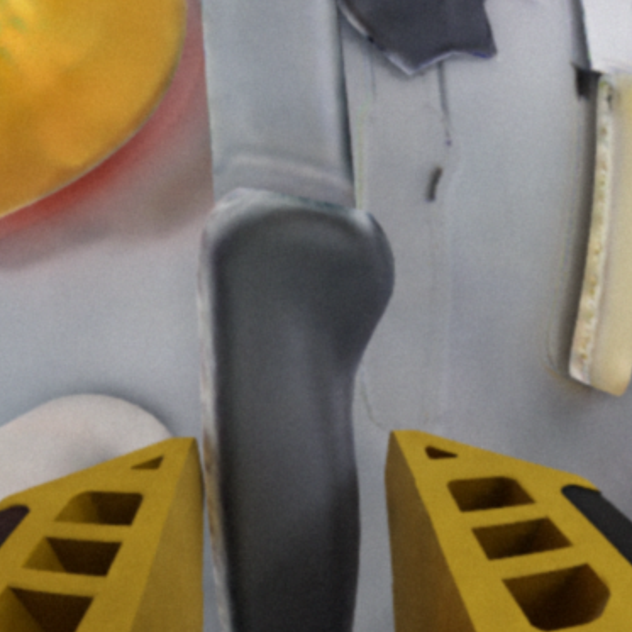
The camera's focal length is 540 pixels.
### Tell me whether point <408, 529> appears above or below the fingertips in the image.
below

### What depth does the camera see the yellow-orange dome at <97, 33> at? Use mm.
151

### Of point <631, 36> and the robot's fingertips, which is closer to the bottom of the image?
the robot's fingertips

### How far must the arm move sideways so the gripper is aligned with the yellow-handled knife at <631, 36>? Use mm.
right: 154

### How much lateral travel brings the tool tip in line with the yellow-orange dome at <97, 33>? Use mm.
left: 61

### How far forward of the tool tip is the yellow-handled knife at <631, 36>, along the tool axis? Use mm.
150

